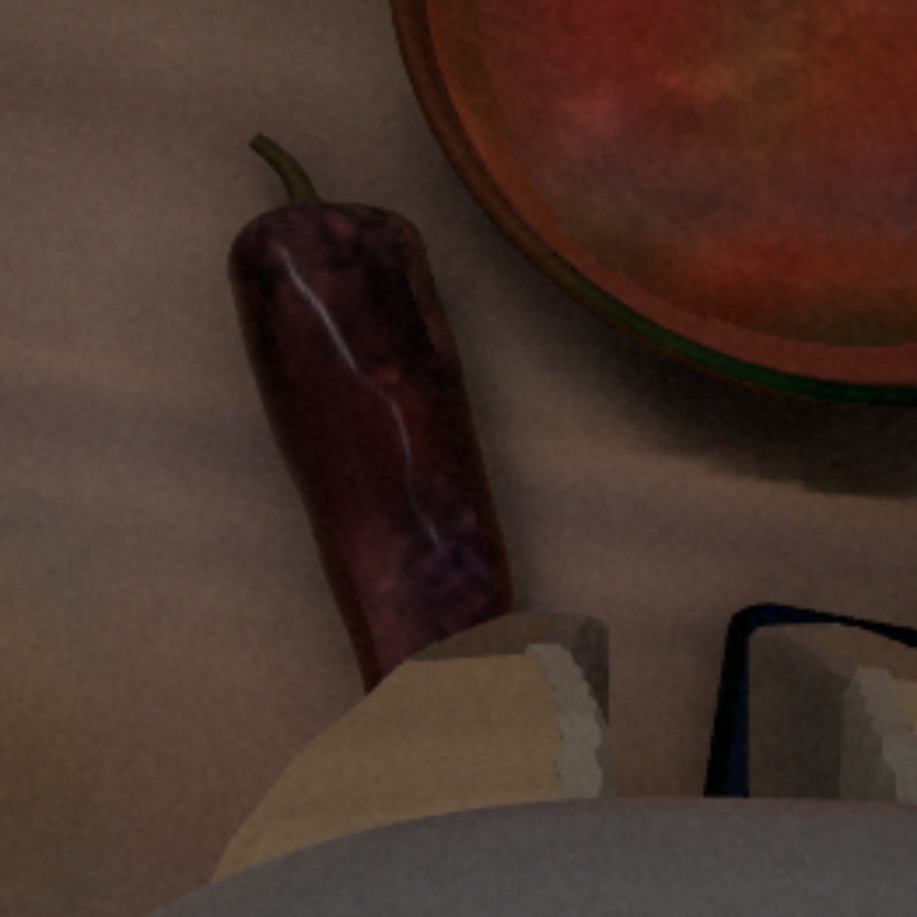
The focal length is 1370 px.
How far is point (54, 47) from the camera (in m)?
0.333
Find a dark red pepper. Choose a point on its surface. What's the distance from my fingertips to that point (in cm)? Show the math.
Where the fingertips would meet: at (662, 698), depth ~ 18.7 cm
Dark red pepper: at (341, 425), depth ~ 27.3 cm
Forward = object depth - fingertip depth = 27.3 - 18.7 = 8.6 cm
Right of the fingertips ~ -5.9 cm
Down from the fingertips ~ -2.8 cm
Distance = sqrt(forward**2 + right**2 + down**2) = sqrt(8.6**2 + (-5.9)**2 + (-2.8)**2) = 10.8 cm
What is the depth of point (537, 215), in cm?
29.7
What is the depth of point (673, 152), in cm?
32.4
